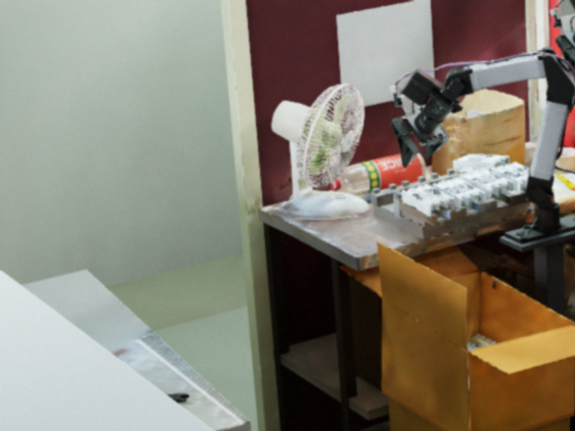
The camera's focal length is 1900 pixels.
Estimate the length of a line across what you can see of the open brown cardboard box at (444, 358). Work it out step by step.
Actual span ~ 40.6 cm
Edge pixels: (411, 411), (497, 278)
Span in pixels = sqrt((497 - 411)**2 + (411 - 278)**2) = 158 px
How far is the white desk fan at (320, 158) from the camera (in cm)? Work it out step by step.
Actual span ~ 30.8 cm
Edge pixels: (316, 99), (325, 217)
Span in pixels = sqrt((325 - 316)**2 + (217 - 99)**2) = 118 px
Depth = focal length * actual span / span in pixels = 1900 * 30.8 / 118 = 495.9 cm
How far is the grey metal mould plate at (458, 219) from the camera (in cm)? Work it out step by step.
Actual span ~ 39.2 cm
Edge pixels: (373, 215), (525, 212)
Span in pixels = sqrt((525 - 373)**2 + (215 - 212)**2) = 152 px
Depth = focal length * actual span / span in pixels = 1900 * 39.2 / 152 = 490.0 cm
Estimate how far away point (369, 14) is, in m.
5.137
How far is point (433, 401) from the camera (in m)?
4.533
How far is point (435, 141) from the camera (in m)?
4.676
